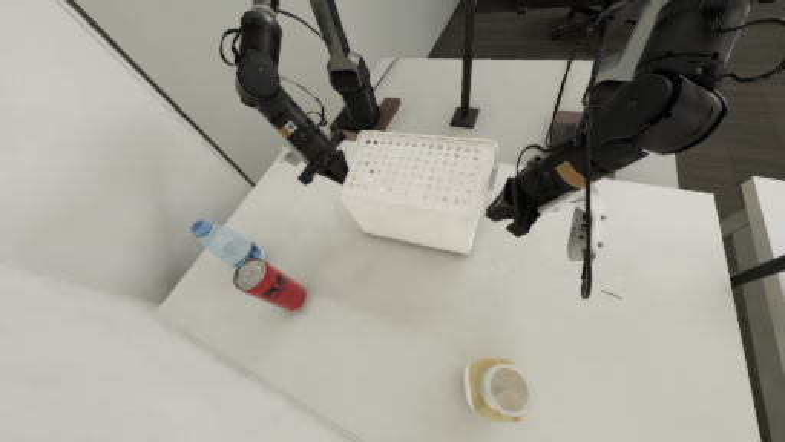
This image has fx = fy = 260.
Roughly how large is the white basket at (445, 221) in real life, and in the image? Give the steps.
Real size ≈ 26.1 cm
Opposite edges: (349, 170), (487, 199)
Size in pixels = √((487 − 349)² + (199 − 170)²) = 141 px
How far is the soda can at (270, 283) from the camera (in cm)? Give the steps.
Real size ≈ 5.7 cm
Opposite edges: (262, 300), (278, 268)
Size in pixels = √((278 − 262)² + (300 − 268)²) = 36 px
Depth = focal length × real size ÷ size in pixels = 260 × 5.7 ÷ 36 = 41.2 cm
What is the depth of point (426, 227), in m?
0.46
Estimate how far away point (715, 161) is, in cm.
128.9
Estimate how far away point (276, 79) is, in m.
0.41
